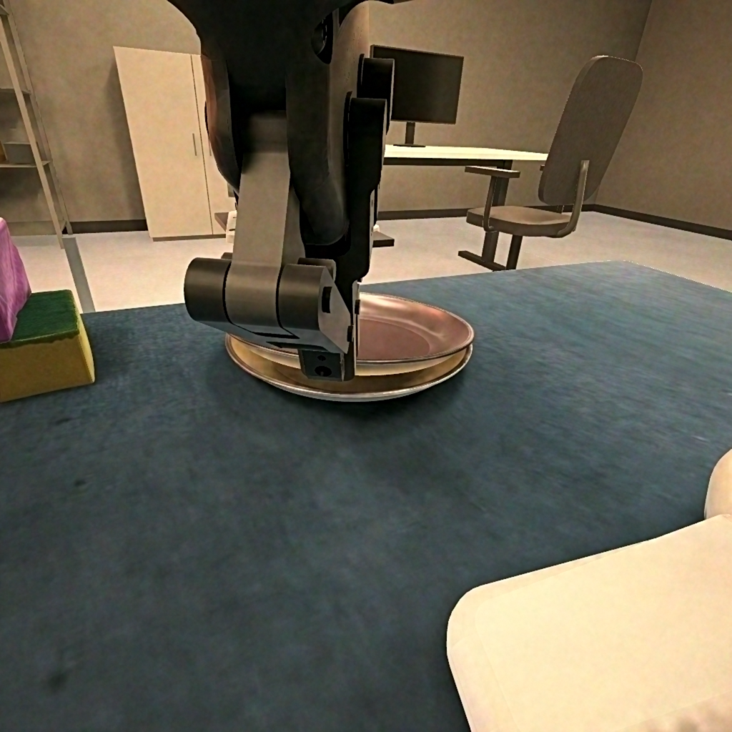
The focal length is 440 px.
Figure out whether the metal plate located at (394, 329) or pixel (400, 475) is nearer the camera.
Pixel (400, 475).
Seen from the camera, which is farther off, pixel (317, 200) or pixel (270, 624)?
Pixel (270, 624).
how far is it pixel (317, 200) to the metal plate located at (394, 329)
192 millimeters.
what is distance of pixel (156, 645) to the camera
112 millimeters.
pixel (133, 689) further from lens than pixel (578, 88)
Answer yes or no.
No.
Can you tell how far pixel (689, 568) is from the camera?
108 millimeters.
